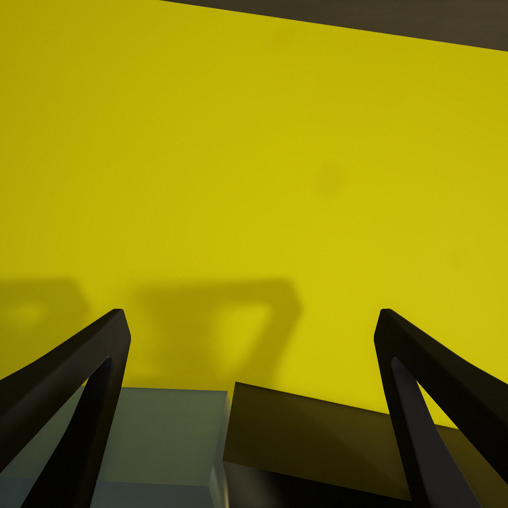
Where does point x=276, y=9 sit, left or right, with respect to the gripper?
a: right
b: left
a

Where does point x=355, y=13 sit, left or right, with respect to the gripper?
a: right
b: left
a

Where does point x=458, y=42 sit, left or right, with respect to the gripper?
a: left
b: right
b

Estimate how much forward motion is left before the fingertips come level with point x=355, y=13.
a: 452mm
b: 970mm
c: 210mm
c

